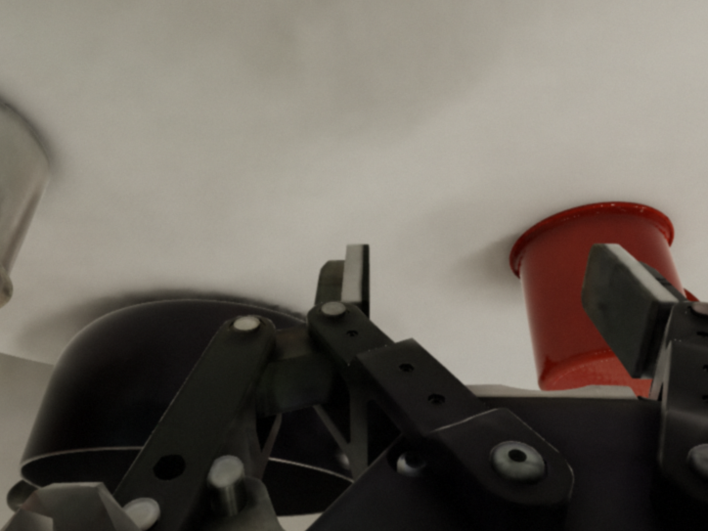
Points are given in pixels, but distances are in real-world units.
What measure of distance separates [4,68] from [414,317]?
28.0 centimetres

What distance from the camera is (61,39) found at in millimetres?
212

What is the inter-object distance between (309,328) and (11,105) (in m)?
0.202

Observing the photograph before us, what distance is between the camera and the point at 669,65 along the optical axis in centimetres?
21.5

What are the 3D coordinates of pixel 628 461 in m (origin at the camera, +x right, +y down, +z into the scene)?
(0.042, 0.030, 0.084)

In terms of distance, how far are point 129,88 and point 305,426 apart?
217 millimetres

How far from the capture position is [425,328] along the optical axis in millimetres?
413

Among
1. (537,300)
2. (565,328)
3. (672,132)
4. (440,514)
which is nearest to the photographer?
(440,514)

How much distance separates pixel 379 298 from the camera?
37.7 cm

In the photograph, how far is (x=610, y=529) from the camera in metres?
0.072

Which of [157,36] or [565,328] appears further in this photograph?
[565,328]

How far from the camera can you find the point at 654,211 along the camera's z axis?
28.7cm

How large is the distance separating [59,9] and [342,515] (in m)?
0.208

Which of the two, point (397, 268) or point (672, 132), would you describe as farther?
point (397, 268)

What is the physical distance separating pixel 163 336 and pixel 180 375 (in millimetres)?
29

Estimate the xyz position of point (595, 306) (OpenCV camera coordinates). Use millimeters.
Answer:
(68, 12, 156)

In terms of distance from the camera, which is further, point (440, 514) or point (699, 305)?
point (699, 305)

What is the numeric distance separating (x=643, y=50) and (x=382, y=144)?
0.361 feet

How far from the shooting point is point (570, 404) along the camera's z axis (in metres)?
0.094

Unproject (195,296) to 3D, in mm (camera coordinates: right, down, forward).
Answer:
(-109, 21, 380)

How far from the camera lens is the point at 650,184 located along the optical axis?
0.273 meters

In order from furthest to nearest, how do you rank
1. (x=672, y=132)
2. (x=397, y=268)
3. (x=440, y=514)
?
(x=397, y=268), (x=672, y=132), (x=440, y=514)

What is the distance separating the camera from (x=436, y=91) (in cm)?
22.8
